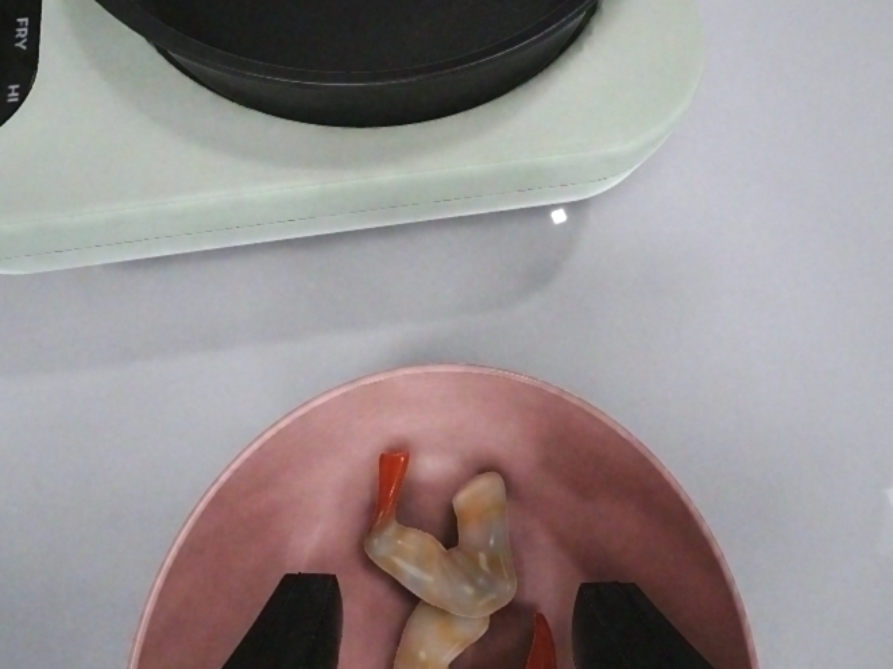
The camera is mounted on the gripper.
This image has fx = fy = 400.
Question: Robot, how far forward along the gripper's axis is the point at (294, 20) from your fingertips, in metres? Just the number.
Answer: 0.06

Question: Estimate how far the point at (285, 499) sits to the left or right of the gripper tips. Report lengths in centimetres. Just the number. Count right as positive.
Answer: -5

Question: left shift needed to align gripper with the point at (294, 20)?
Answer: yes

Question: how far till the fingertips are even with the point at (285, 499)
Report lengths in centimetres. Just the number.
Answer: 2

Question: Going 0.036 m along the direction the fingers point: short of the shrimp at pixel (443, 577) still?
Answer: no

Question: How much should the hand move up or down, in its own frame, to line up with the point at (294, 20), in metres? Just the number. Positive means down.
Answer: -0.16

